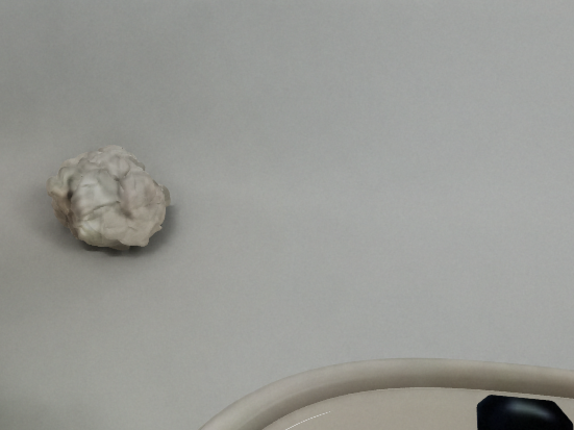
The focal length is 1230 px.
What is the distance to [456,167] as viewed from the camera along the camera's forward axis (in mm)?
460

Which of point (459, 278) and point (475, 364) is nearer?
point (475, 364)

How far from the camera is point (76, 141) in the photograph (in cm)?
45.4

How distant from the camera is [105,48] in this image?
493 mm

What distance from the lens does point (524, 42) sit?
517 millimetres

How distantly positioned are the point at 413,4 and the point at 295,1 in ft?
0.167

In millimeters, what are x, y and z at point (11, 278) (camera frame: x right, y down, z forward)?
(-91, 21, 405)

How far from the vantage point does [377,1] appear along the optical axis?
529mm

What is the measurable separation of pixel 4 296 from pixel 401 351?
13.0 cm

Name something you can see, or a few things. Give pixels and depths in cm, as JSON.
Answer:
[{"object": "crumpled paper ball", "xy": [119, 208], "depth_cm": 40.3}]

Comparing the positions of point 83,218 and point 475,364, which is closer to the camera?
point 475,364

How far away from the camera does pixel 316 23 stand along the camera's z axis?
515 millimetres

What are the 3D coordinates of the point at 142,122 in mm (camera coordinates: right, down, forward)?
(-55, -35, 464)

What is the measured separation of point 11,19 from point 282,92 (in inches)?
4.63

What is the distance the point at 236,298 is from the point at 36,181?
0.088 meters

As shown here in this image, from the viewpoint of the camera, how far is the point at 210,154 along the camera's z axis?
0.454 meters

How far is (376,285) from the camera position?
0.416 m

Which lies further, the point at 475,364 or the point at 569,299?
the point at 569,299
